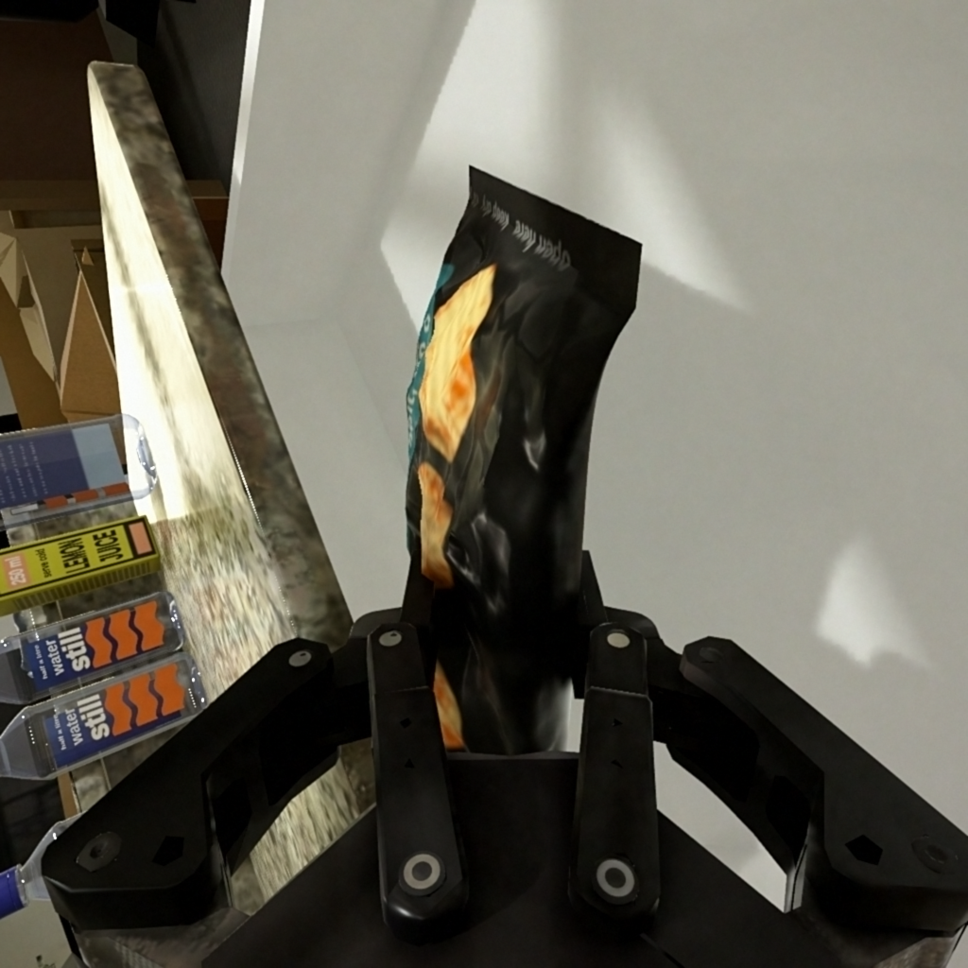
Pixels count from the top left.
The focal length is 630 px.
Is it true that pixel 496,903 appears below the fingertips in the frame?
yes
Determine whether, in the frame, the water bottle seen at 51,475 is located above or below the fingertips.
above
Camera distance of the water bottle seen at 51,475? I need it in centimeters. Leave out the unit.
43.4
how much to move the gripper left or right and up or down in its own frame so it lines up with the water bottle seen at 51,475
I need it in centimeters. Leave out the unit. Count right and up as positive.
-30.2, -6.9
